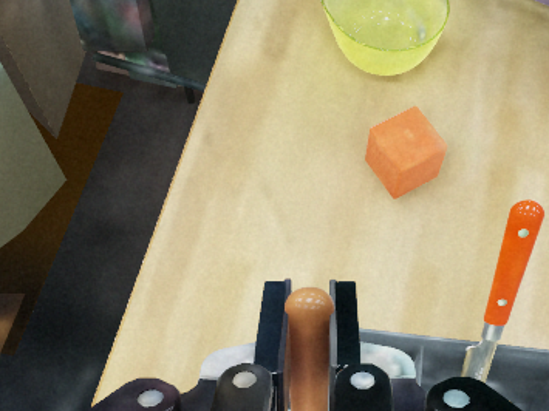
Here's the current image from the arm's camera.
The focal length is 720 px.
Looking down the gripper's axis, how far ahead of the tips is the red handled knife at (532,215)?
[A] 0.179 m
[B] 0.514 m
[C] 0.304 m
[D] 0.871 m
A

By how much, and which way, is the red handled knife at (532,215) off to the side of the gripper?
[A] 0.111 m to the right
[B] 0.111 m to the left
A

